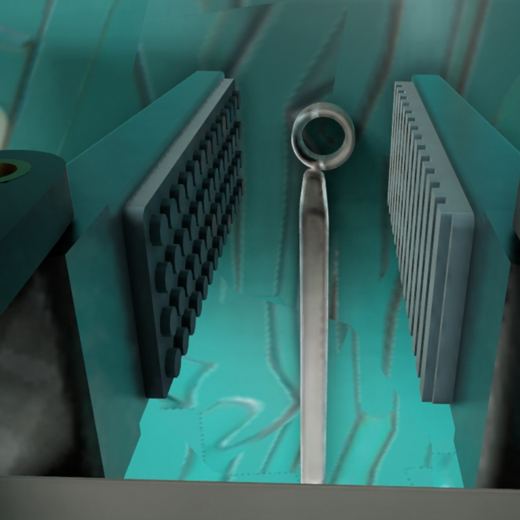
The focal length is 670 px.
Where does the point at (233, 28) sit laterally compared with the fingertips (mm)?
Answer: left: 15
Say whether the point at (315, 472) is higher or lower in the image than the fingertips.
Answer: lower
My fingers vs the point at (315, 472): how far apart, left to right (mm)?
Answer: left: 1
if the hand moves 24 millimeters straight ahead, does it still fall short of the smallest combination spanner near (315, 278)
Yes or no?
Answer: no
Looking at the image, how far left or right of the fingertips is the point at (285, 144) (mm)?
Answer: left: 7
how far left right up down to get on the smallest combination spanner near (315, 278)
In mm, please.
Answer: left: 1 and down: 32
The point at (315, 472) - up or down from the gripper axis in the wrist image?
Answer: down
